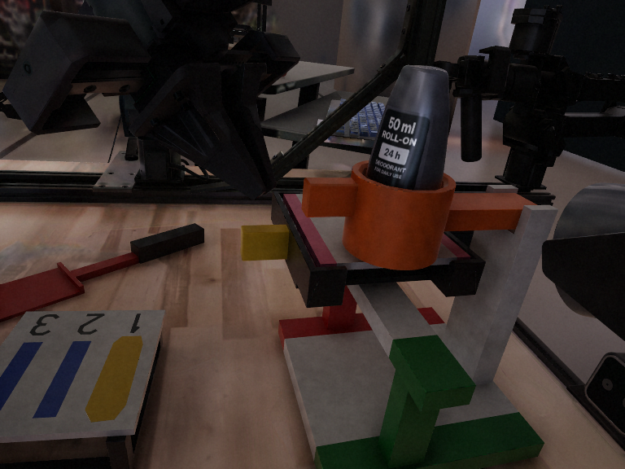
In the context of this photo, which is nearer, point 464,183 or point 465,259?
point 465,259

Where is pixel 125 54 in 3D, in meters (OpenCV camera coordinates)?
(-0.079, -0.076, 0.177)

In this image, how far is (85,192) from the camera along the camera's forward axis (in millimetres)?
574

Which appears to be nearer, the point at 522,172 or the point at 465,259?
the point at 465,259

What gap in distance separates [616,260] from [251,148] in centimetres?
19.8

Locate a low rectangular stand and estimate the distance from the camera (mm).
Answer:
[57, 379], 260 mm

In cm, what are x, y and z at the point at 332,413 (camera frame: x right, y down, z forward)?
(1.3, 12.0, 28.0)

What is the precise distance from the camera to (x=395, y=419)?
0.236m

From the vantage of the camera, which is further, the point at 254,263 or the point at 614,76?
the point at 614,76

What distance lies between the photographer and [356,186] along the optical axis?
0.232 metres

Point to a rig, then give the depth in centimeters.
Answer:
[398, 360], 22.6 centimeters

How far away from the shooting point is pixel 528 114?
0.668m

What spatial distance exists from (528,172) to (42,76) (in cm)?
72.5

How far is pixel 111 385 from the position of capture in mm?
259

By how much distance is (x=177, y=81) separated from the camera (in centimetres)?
20.7

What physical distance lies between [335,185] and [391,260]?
52 mm

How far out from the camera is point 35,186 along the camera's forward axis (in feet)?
1.848

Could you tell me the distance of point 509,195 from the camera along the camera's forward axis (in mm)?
281

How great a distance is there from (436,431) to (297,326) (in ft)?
0.444

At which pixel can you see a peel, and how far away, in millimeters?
(55, 280), 405 millimeters
